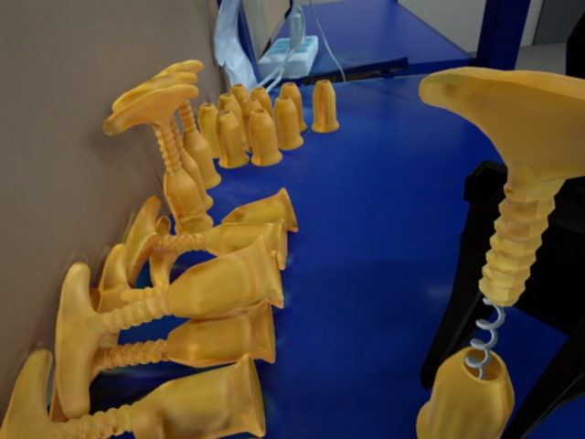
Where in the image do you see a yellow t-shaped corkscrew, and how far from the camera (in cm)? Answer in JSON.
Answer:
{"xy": [543, 157], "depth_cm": 7.7}

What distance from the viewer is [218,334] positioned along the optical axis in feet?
0.596

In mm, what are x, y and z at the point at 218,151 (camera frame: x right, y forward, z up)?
(-84, 412, 76)

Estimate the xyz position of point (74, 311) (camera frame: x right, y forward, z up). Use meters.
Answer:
(-0.110, 0.185, -0.046)

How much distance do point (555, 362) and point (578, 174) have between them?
85 mm

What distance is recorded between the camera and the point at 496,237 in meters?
0.099

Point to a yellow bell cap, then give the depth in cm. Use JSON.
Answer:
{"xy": [322, 114], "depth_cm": 43.1}

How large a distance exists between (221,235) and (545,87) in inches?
7.88

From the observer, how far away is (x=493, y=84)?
85 mm

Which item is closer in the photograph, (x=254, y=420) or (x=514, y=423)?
(x=514, y=423)

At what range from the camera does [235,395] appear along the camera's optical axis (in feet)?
0.509

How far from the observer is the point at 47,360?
180 millimetres

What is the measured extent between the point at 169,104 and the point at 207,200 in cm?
10.1

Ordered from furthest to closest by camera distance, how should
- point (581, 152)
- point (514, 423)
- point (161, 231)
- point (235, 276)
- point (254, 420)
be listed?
point (161, 231) > point (235, 276) > point (254, 420) > point (514, 423) > point (581, 152)

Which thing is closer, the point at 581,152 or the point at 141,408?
the point at 581,152

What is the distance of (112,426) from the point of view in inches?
6.21

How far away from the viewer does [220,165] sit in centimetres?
39.7

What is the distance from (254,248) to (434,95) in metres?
0.112

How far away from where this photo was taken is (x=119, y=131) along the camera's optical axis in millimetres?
223

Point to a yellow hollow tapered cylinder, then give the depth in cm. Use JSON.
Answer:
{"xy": [259, 116], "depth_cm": 36.2}
